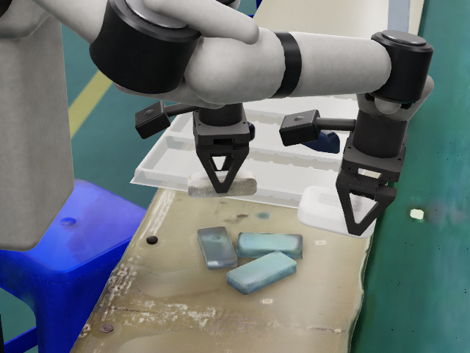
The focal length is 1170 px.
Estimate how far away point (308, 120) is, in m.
1.304
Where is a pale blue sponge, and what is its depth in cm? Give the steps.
Location: (282, 263)
Opposite edges: (231, 286), (292, 259)
Span in the image = sqrt((292 - 231)**2 + (286 - 259)**2) = 67 px
True span ~ 8.8 cm
Distance = focal length * true span / span in the image = 1170 * 8.8 / 67 = 153.7 cm
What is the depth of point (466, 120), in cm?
192.0
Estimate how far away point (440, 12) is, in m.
2.383
